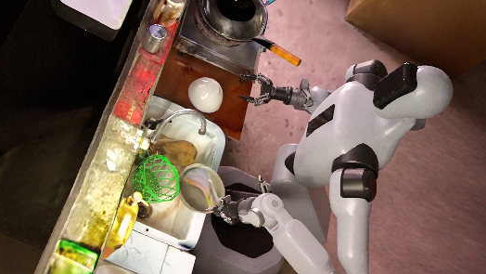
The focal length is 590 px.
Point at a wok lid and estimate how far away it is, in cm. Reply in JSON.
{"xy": [231, 5], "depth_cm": 224.9}
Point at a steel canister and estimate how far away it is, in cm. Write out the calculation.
Pixel: (151, 38)
Edges: (148, 51), (160, 26)
Size in pixels = √((160 − 148)² + (51 − 26)²) = 28 px
Actual size ≈ 8.5 cm
Depth = focal length × actual size / size in pixels = 590 × 8.5 / 28 = 179.1 cm
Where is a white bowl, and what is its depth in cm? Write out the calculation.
Pixel: (199, 88)
Edges: (205, 77), (205, 112)
Size in pixels = 112 − 77 = 35 px
Actual size ≈ 13.5 cm
Depth = focal length × actual size / size in pixels = 590 × 13.5 / 35 = 227.6 cm
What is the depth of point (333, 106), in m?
1.81
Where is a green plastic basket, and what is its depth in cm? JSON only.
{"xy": [139, 189], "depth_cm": 180.8}
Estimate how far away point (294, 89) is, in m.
2.15
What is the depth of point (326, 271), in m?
1.63
